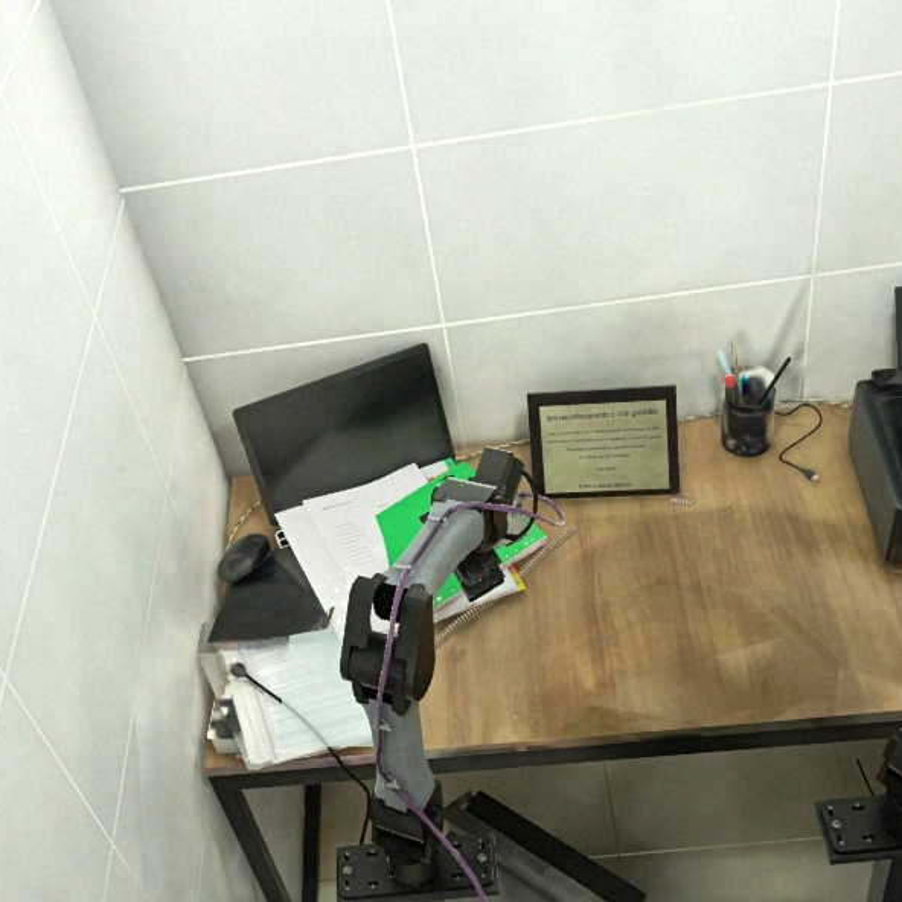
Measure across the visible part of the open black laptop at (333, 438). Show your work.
Actual span ≈ 33.6 cm
Edges: (251, 468), (441, 401)
Apparent span = √((441 − 251)² + (468 − 401)²) = 201 px
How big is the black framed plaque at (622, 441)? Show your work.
Actual span ≈ 23.3 cm
Edges: (530, 446), (677, 439)
Apparent span = √((677 − 530)² + (446 − 439)²) = 147 px
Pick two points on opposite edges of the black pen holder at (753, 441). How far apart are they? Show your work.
Actual span ≈ 15.2 cm
Edges: (748, 364), (748, 456)
Apparent span = 456 − 364 = 92 px
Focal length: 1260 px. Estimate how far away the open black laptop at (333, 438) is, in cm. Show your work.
Depth = focal length × actual span ÷ apparent span = 1260 × 33.6 ÷ 201 = 210.6 cm
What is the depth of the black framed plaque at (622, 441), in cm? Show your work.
Depth = focal length × actual span ÷ apparent span = 1260 × 23.3 ÷ 147 = 199.7 cm
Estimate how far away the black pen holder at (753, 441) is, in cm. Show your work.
Depth = focal length × actual span ÷ apparent span = 1260 × 15.2 ÷ 92 = 208.2 cm
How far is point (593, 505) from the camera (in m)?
2.05
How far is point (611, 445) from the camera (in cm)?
202.3
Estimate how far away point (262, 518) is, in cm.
215.8
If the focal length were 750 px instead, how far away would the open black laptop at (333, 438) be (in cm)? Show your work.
Depth = focal length × actual span ÷ apparent span = 750 × 33.6 ÷ 201 = 125.4 cm
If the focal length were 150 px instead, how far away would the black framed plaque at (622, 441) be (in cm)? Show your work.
Depth = focal length × actual span ÷ apparent span = 150 × 23.3 ÷ 147 = 23.8 cm
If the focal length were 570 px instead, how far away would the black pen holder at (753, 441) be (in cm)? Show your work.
Depth = focal length × actual span ÷ apparent span = 570 × 15.2 ÷ 92 = 94.2 cm
